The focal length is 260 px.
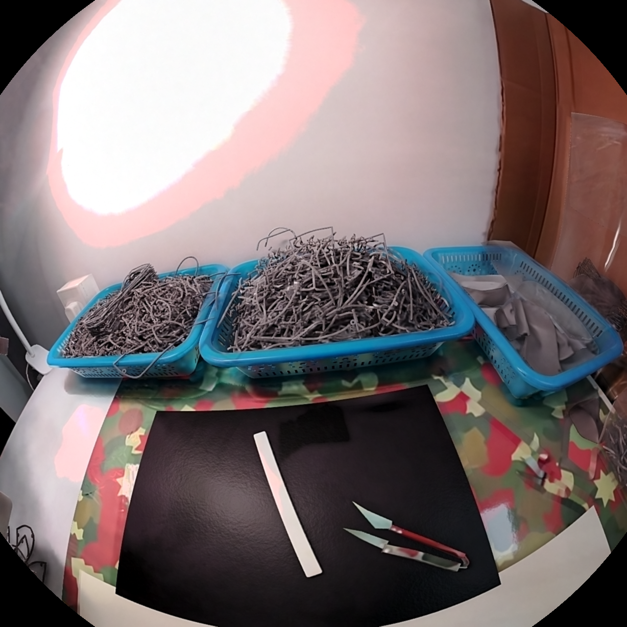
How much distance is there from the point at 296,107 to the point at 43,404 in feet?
1.931

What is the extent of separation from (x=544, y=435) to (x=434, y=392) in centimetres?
13.6

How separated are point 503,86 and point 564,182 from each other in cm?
19.7

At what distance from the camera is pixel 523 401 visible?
0.681 ft

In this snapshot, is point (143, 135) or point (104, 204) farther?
point (104, 204)

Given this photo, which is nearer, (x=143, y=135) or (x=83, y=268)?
(x=143, y=135)

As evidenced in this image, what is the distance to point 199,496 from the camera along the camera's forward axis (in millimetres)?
172

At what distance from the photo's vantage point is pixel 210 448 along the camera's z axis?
8.32 inches

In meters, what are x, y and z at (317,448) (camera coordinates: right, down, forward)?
(0.003, 0.117, 0.208)

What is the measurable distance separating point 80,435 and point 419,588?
15.16 inches

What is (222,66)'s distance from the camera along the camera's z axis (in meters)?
0.228

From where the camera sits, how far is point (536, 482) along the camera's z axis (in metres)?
0.138

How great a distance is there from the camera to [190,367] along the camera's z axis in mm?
285

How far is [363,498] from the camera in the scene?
0.167 meters

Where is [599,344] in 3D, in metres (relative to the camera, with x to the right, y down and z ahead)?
(0.367, 0.039, 0.192)

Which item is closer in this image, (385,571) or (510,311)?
(385,571)

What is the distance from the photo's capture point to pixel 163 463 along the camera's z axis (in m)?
0.196
